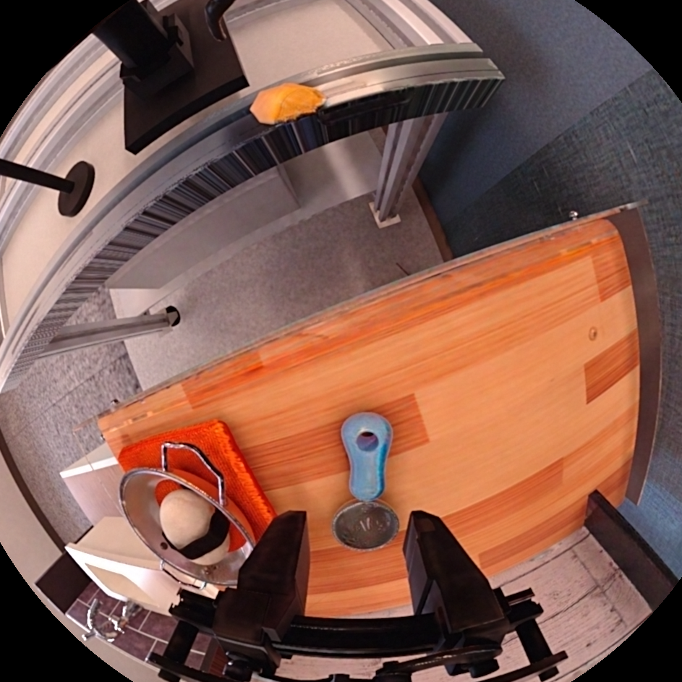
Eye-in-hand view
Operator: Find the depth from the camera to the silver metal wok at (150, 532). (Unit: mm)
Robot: 130 mm
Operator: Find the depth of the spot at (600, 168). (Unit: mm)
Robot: 135 mm
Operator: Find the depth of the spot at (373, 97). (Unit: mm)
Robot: 117 mm
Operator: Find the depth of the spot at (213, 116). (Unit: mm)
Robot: 120 mm
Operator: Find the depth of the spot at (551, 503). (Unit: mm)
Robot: 142 mm
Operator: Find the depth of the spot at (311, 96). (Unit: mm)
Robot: 110 mm
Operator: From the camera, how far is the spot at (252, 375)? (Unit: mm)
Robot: 137 mm
